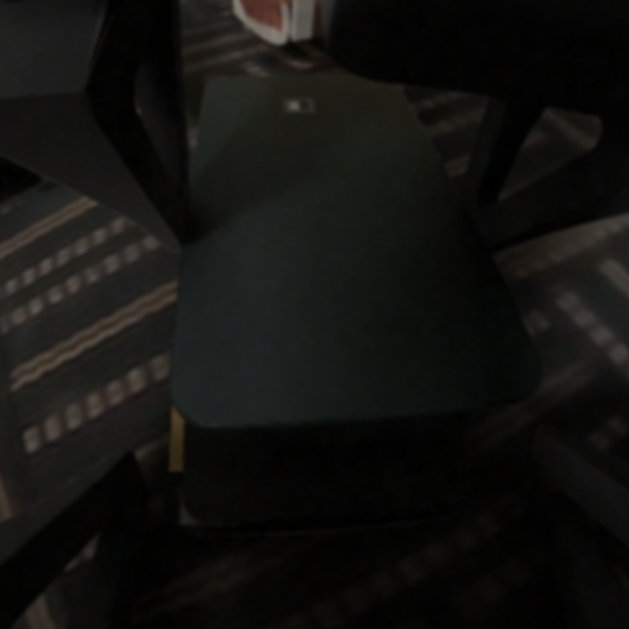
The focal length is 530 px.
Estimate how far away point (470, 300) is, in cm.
10.9
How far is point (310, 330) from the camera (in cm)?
10.1
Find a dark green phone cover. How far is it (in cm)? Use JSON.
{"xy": [318, 180], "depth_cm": 13.5}
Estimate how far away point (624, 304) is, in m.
0.144
